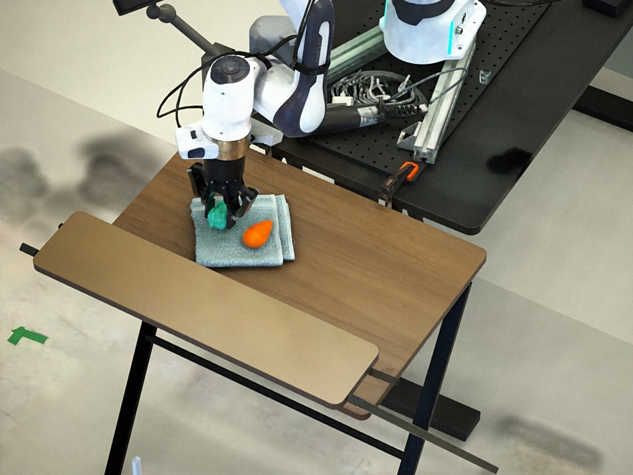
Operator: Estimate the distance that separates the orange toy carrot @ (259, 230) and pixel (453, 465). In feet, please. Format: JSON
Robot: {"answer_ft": 2.8}
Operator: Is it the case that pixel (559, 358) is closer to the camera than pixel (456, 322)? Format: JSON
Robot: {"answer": false}
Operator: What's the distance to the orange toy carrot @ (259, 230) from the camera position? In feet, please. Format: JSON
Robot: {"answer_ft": 14.5}
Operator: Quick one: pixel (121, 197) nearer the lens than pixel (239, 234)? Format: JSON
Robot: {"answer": false}
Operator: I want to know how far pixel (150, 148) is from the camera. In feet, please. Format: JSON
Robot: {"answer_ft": 18.4}
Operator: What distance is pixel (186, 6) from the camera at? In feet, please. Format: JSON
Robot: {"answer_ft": 19.5}
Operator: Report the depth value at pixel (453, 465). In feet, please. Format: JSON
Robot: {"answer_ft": 16.4}
